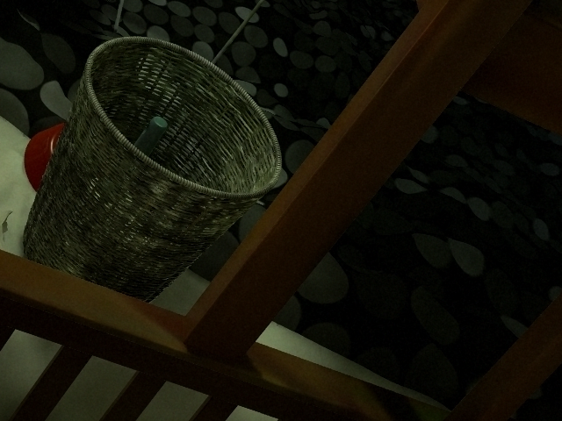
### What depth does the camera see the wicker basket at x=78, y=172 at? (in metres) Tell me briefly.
The wicker basket at x=78, y=172 sits about 2.14 metres away.

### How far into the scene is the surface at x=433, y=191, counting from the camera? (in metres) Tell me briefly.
2.87 metres.

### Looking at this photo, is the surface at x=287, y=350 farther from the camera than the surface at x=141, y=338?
Yes.

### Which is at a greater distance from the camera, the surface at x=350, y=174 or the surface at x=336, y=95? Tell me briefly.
The surface at x=336, y=95 is more distant.

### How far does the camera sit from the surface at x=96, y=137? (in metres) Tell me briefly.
Approximately 2.10 metres.

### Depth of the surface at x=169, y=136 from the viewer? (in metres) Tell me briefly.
2.33 metres, roughly.

